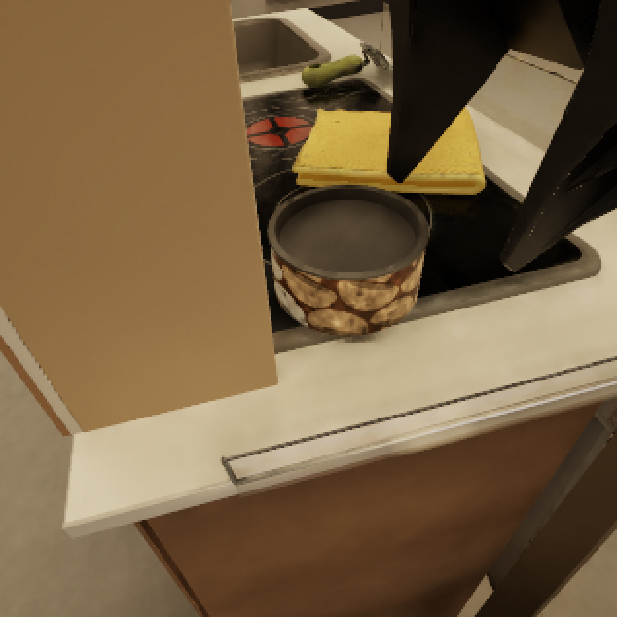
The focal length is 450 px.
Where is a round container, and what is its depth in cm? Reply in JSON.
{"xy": [362, 259], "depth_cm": 17.6}
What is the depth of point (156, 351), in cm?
14.6
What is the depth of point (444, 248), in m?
0.217
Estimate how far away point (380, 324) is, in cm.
17.7
